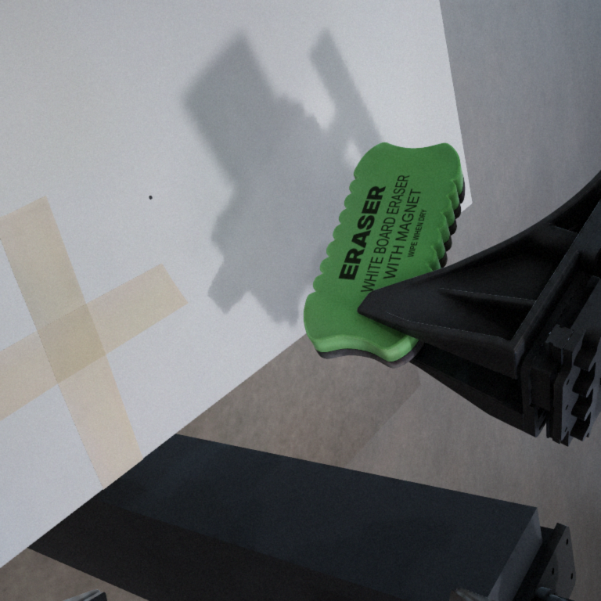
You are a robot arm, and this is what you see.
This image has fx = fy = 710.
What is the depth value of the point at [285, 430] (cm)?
158.2
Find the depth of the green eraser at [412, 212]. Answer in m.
0.346
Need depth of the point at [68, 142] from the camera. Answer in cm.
29.8
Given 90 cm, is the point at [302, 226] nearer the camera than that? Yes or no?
Yes.
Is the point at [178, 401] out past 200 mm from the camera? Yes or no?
Yes.
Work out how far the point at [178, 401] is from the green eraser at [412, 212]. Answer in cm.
14.7
